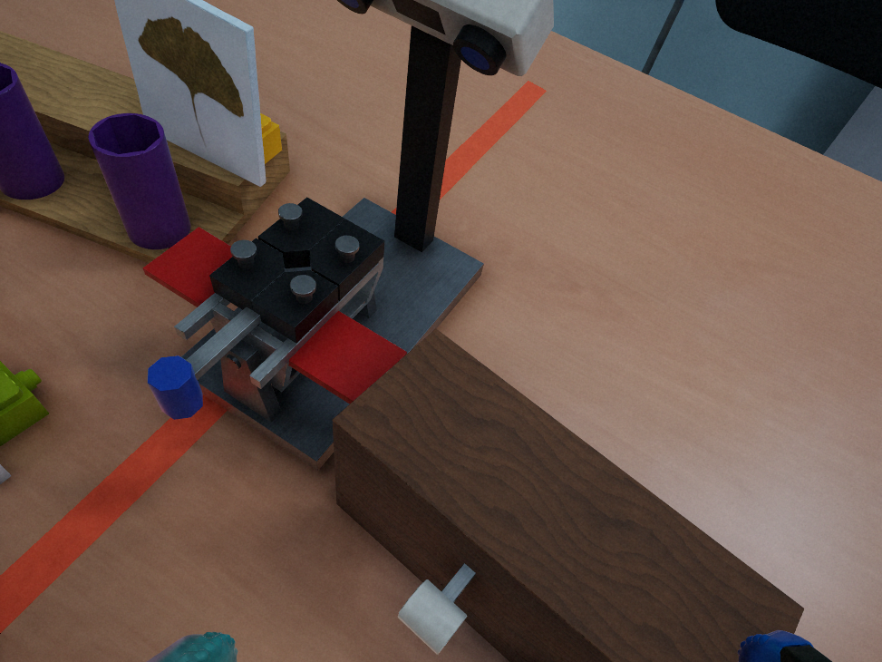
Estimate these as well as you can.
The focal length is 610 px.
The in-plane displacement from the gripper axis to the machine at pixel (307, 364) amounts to 75 millimeters to the left and 26 millimeters down.
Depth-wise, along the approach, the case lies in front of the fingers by 84 millimeters.
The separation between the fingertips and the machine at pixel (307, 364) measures 183 millimeters.
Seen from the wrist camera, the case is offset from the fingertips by 8 millimeters to the right.
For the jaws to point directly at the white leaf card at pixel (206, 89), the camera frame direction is up.
